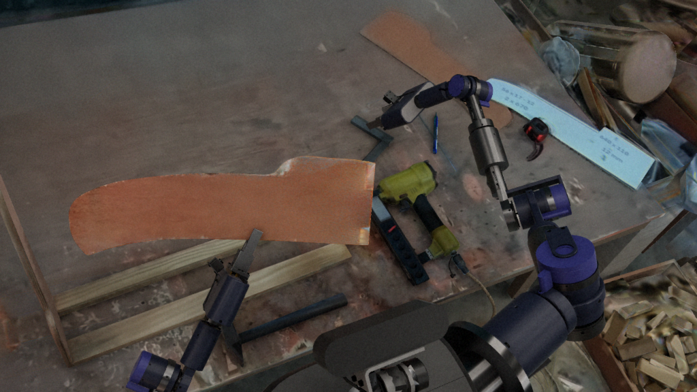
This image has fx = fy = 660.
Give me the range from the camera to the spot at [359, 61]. about 209 cm
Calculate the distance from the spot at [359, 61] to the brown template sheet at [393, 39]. about 16 cm
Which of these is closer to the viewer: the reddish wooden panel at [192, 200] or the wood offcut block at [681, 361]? the reddish wooden panel
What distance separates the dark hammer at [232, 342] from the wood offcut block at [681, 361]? about 169 cm
